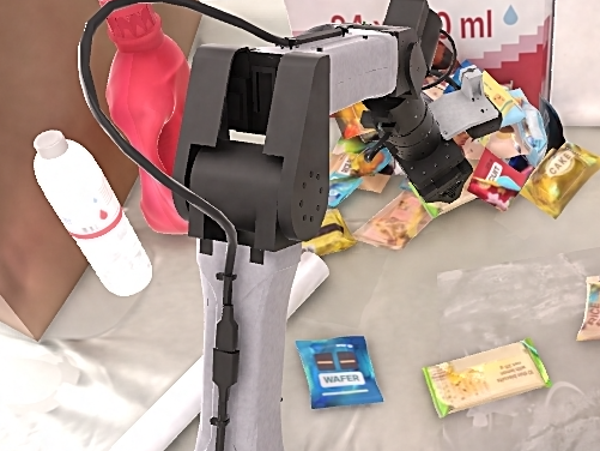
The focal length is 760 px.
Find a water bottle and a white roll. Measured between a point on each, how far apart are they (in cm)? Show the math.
Water bottle: at (61, 179), depth ~ 77.9 cm
White roll: at (162, 415), depth ~ 77.2 cm
Difference across the image ~ 26.3 cm
Depth difference = 77.9 - 77.2 = 0.7 cm
Total distance = sqrt(difference across the image**2 + depth difference**2) = sqrt(26.3**2 + 0.7**2) = 26.3 cm
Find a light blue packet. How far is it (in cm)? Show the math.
Position in the image: (528, 128)
Edges: (524, 100), (540, 161)
Apparent span = sqrt((540 - 524)**2 + (161 - 100)**2) = 63 px
True span ~ 8.0 cm
Depth = focal length * true span / apparent span = 760 * 8.0 / 63 = 96.5 cm
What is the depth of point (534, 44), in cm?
98.8
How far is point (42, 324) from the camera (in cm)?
90.2
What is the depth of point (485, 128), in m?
0.862
